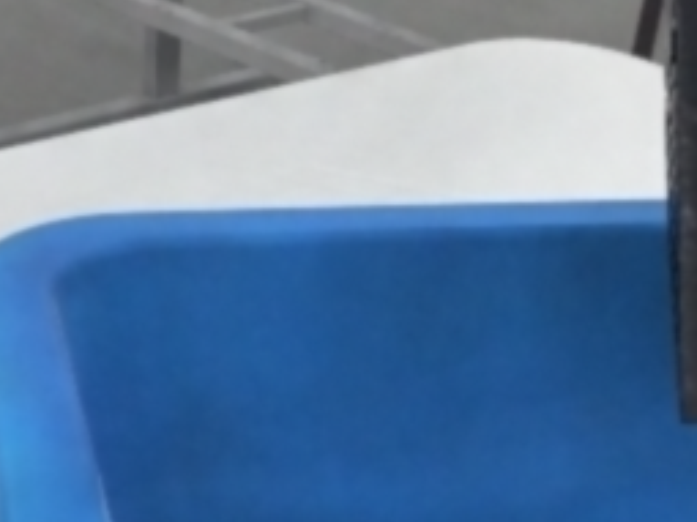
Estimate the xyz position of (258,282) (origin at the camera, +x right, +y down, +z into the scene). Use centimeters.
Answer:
(-1.3, 0.3, 32.5)

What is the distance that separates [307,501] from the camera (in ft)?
1.093

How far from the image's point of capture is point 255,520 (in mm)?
332

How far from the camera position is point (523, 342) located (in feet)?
1.113

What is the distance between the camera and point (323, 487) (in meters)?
0.334

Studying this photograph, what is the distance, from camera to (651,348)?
1.136 ft

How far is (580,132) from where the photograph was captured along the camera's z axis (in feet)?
2.009

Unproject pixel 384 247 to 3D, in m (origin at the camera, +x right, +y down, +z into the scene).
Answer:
(0.005, -0.002, 0.329)

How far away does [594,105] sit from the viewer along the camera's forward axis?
24.94 inches

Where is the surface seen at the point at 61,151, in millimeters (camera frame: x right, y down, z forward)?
(-70, -27, 570)

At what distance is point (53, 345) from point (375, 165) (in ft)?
0.980

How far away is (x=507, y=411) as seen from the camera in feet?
1.120

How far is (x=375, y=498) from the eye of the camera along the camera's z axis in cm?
33.6

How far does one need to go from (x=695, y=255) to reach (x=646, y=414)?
1.90 inches
